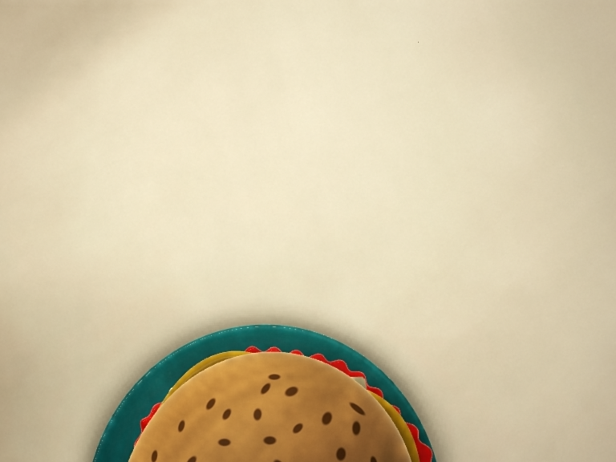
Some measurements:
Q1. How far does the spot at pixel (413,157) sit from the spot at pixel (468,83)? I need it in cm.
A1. 3.6cm.

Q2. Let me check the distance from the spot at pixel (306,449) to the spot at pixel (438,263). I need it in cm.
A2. 10.2cm.

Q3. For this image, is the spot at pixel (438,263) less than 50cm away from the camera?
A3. Yes.

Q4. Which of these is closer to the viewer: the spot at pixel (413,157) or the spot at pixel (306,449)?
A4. The spot at pixel (306,449).

